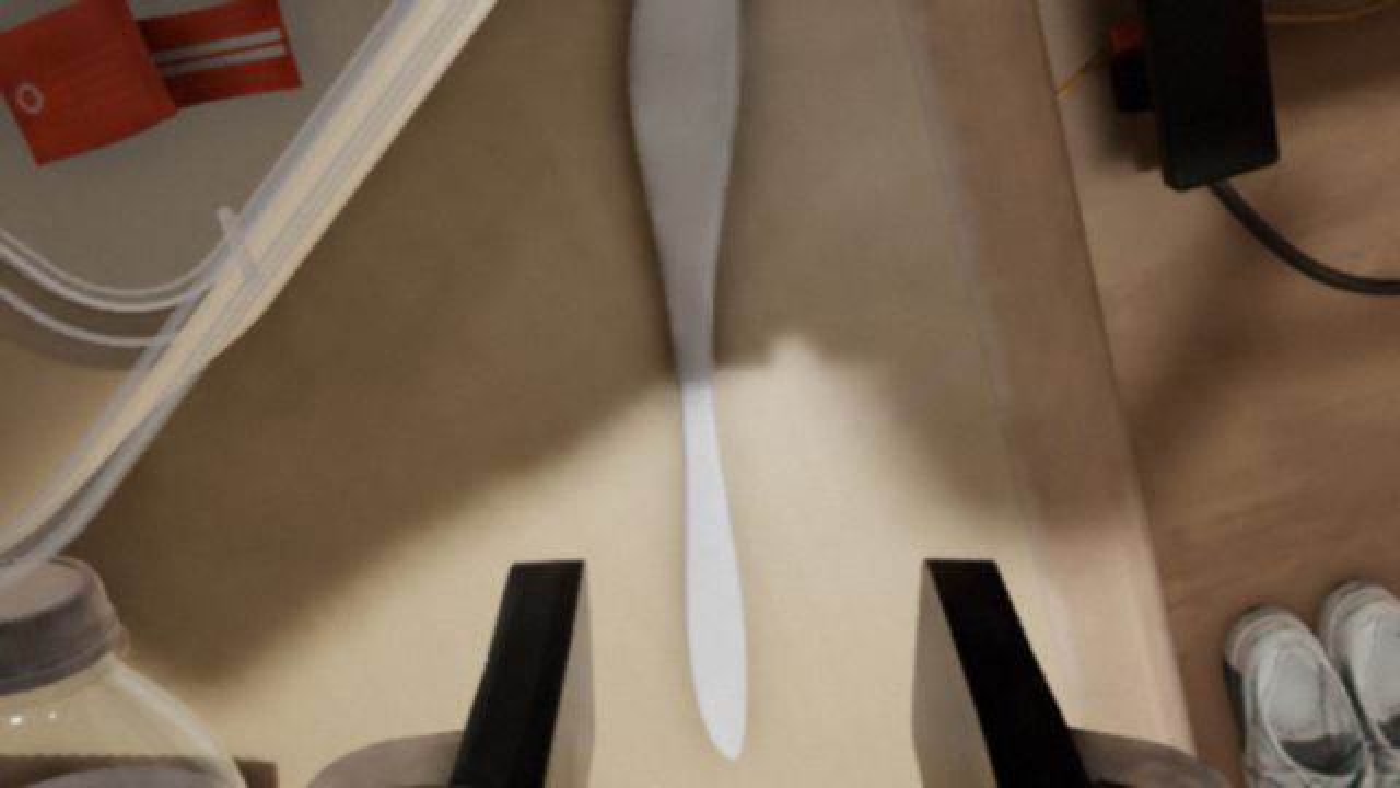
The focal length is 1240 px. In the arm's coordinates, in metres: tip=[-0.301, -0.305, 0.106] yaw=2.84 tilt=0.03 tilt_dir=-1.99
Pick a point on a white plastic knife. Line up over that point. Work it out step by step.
White plastic knife: at (679, 184)
Going straight down, the gripper lands at: (727, 354)
Offset right in the image: about -0.009 m
Offset up in the image: about 0.032 m
Image right, in the arm's axes = (cos(yaw), sin(yaw)) = (cos(2.84), sin(2.84)) = (-0.955, 0.297)
Image up, in the arm's axes = (-sin(yaw), cos(yaw)) = (-0.297, -0.955)
Move = offset right * image right + offset up * image up = -0.009 * (-0.955, 0.297) + 0.032 * (-0.297, -0.955) = (-0.001, -0.033) m
Goal = tip + move = (-0.301, -0.305) + (-0.001, -0.033) = (-0.302, -0.338) m
Length of the move = sqrt((-0.001)^2 + (-0.033)^2) = 0.033 m
Lined up already (within 0.02 m)? 0.033 >= 0.02, so no
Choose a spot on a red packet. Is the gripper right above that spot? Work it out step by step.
Red packet: at (108, 73)
Going straight down, the gripper lands at: (727, 354)
Offset right in the image: about -0.101 m
Offset up in the image: about 0.050 m
Image right, in the arm's axes = (cos(yaw), sin(yaw)) = (cos(2.84), sin(2.84)) = (-0.955, 0.297)
Image up, in the arm's axes = (-sin(yaw), cos(yaw)) = (-0.297, -0.955)
Move = offset right * image right + offset up * image up = -0.101 * (-0.955, 0.297) + 0.050 * (-0.297, -0.955) = (0.082, -0.078) m
Goal = tip + move = (-0.301, -0.305) + (0.082, -0.078) = (-0.219, -0.383) m
Length of the move = sqrt(0.082^2 + (-0.078)^2) = 0.113 m
Lined up (within 0.02 m)? 0.113 >= 0.02, so no
